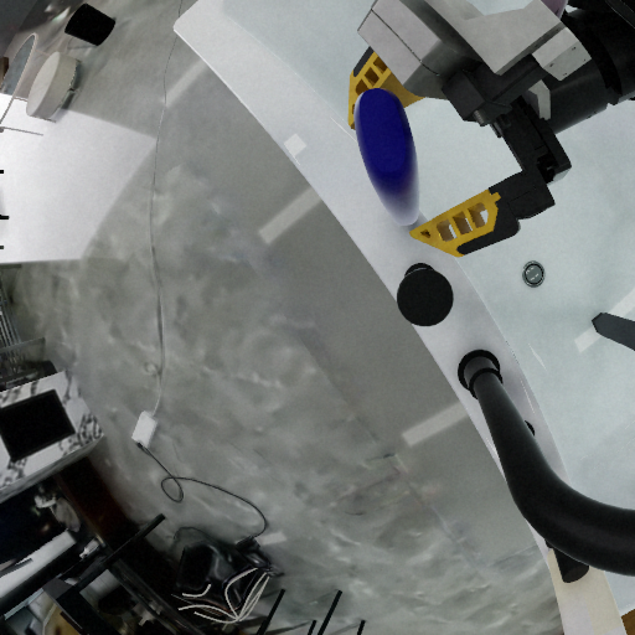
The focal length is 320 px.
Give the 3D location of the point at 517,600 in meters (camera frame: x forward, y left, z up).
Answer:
(0.859, -0.945, -1.337)

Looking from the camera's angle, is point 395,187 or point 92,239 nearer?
point 395,187

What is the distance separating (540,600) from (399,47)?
6.369 feet

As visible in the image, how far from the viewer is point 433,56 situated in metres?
0.07

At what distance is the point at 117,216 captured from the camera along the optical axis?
1174 millimetres

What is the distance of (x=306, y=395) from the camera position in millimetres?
1006

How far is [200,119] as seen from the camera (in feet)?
3.21

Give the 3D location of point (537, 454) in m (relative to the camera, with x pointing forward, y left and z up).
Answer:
(0.126, -0.113, -0.070)

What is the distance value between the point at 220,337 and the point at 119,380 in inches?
27.55

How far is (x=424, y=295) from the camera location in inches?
4.75

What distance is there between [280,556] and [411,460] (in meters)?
0.84

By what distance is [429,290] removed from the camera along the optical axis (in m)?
0.12

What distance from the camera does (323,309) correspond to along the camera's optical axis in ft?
3.10

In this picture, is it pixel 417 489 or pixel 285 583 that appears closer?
pixel 417 489

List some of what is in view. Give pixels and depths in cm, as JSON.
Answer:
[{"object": "black gooseneck tub spout", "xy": [584, 541], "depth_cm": 6.5}, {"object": "silver tub drain", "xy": [531, 275], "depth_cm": 64.9}, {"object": "blue bottle", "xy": [387, 118], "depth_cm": 12.2}]

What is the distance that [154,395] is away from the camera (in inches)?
48.97

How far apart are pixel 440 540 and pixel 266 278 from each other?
3.771 feet

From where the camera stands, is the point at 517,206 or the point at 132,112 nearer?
the point at 517,206
